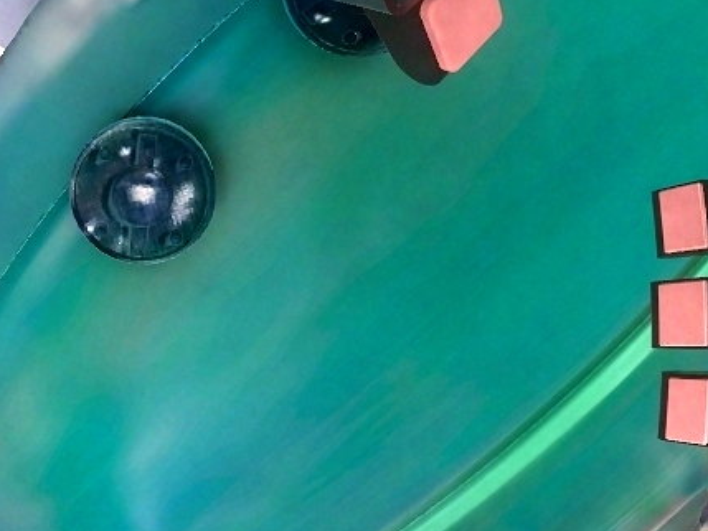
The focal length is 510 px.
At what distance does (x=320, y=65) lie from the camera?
0.767ft

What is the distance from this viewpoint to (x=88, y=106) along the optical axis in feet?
0.681

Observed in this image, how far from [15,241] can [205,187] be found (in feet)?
0.358

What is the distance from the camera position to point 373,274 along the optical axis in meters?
0.301

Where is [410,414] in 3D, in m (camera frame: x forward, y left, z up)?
(0.372, -0.041, -0.113)

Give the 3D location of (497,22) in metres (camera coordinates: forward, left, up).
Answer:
(0.108, -0.033, 0.058)

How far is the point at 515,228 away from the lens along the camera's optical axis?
31.9 centimetres

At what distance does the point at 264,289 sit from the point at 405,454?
0.201 meters

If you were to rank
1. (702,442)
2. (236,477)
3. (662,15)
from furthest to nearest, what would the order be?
(236,477) > (662,15) > (702,442)

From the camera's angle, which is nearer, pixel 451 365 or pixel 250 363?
pixel 250 363

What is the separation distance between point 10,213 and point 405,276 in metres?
0.227

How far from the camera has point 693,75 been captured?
0.306m

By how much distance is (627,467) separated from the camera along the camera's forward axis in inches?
22.96

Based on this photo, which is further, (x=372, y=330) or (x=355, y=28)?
(x=372, y=330)

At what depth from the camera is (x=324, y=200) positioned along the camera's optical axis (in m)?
0.269

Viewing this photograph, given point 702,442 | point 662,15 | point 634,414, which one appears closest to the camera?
point 702,442

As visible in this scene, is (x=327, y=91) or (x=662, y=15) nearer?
(x=327, y=91)

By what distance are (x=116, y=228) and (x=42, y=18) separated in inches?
4.12

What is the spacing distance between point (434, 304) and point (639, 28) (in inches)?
9.15

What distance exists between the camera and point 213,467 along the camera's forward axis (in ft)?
1.107

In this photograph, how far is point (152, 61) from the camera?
0.208 metres

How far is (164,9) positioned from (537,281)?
292 mm

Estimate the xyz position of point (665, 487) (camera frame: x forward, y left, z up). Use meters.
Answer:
(0.706, -0.530, -0.388)
